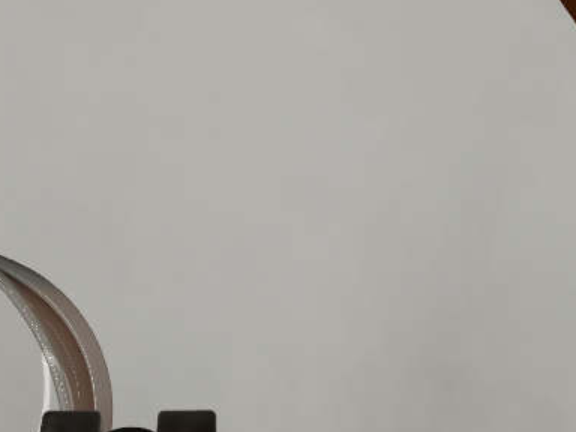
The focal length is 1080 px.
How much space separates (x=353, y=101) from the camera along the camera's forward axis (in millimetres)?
269

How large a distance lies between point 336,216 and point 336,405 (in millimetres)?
46

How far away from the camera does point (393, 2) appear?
10.71 inches

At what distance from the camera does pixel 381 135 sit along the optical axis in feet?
0.88

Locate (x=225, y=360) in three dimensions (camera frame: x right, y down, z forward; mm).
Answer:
(-15, 35, 261)

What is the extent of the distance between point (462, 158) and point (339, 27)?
0.04 metres

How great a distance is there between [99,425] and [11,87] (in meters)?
0.15

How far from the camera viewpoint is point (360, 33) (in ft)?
0.89

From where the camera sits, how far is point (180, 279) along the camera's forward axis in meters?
0.26

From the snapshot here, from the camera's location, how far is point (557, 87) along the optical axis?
27.3 centimetres

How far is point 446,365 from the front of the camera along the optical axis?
0.866ft

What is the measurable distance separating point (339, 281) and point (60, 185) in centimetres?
7.2

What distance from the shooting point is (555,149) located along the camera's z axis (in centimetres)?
27.1

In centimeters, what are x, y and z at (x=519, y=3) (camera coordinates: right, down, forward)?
(5.7, -5.2, 27.4)

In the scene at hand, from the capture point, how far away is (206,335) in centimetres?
26.1

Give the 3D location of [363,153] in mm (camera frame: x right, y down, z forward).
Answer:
(18, -15, 268)

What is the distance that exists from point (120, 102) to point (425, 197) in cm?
7.8

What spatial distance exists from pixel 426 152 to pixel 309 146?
1.13 inches
